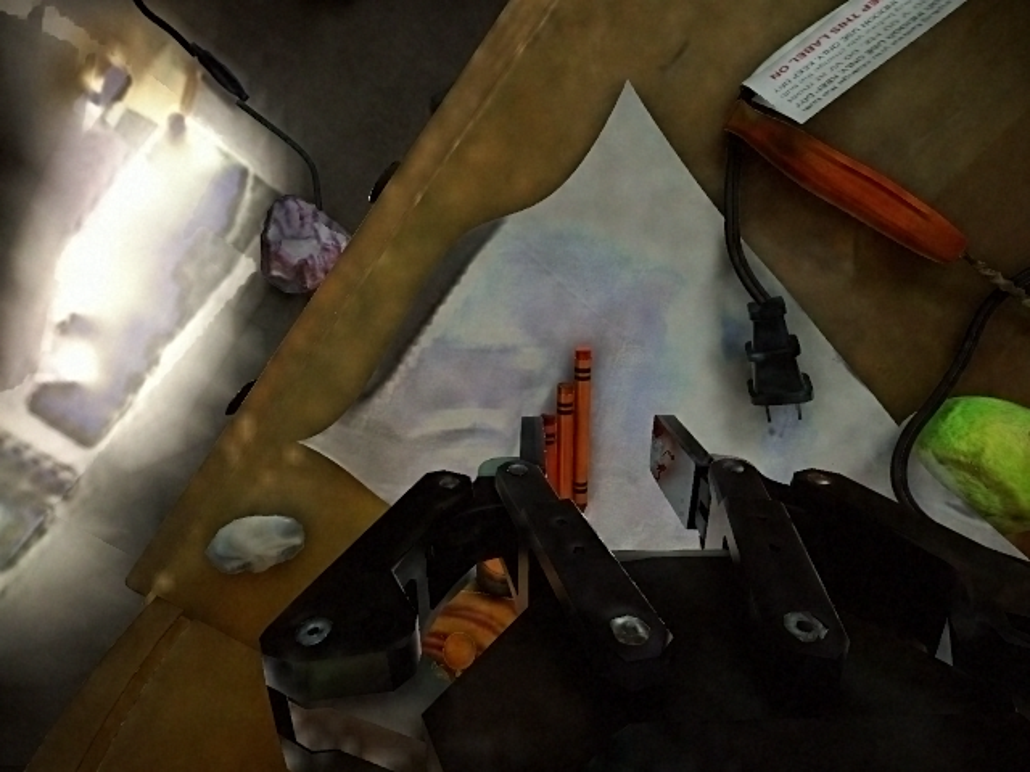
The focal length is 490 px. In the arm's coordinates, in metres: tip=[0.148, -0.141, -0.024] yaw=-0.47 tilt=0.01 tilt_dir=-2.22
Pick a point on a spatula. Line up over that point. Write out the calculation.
Spatula: at (784, 140)
Going straight down, the gripper lands at: (571, 379)
Offset right in the picture ≈ 0.079 m
Offset up in the picture ≈ 0.102 m
Picture right, in the arm's axes = (cos(yaw), sin(yaw)) = (cos(-0.47), sin(-0.47)) = (0.892, -0.453)
Picture up, in the arm's axes = (-sin(yaw), cos(yaw)) = (0.453, 0.892)
Move = offset right · picture right + offset up · picture up = 0.079 · (0.892, -0.453) + 0.102 · (0.453, 0.892) = (0.117, 0.055) m
Target = tip + move = (0.148, -0.141) + (0.117, 0.055) = (0.265, -0.086) m
Distance to move = √(0.117² + 0.055²) = 0.129 m
Lined up before the move (within 0.02 m)? 0.129 ≥ 0.02, so no
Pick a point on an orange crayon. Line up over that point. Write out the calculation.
Orange crayon: at (565, 472)
Going straight down, the gripper lands at: (571, 379)
Offset right in the picture ≈ -0.002 m
Offset up in the picture ≈ -0.046 m
Picture right, in the arm's axes = (cos(yaw), sin(yaw)) = (cos(-0.47), sin(-0.47)) = (0.892, -0.453)
Picture up, in the arm's axes = (-sin(yaw), cos(yaw)) = (0.453, 0.892)
Move = offset right · picture right + offset up · picture up = -0.002 · (0.892, -0.453) + (-0.046) · (0.453, 0.892) = (-0.023, -0.040) m
Target = tip + move = (0.148, -0.141) + (-0.023, -0.040) = (0.125, -0.181) m
Distance to move = √((-0.023)² + (-0.040)²) = 0.046 m
Lined up before the move (within 0.02 m)? 0.046 ≥ 0.02, so no
